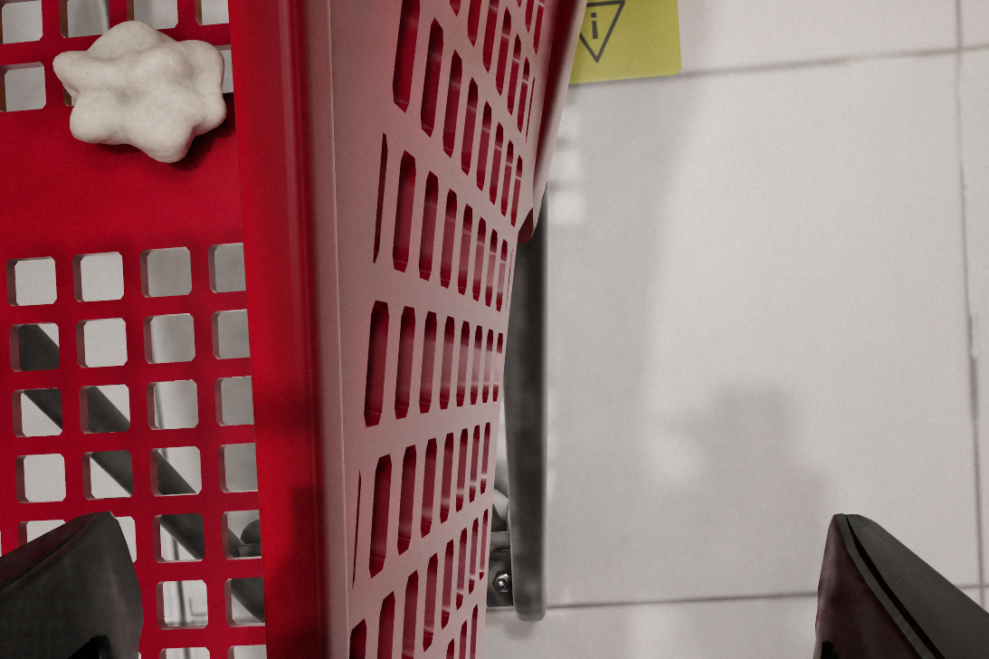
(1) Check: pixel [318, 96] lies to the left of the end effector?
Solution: yes
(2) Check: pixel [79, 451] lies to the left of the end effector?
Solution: yes
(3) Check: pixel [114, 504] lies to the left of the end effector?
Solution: yes
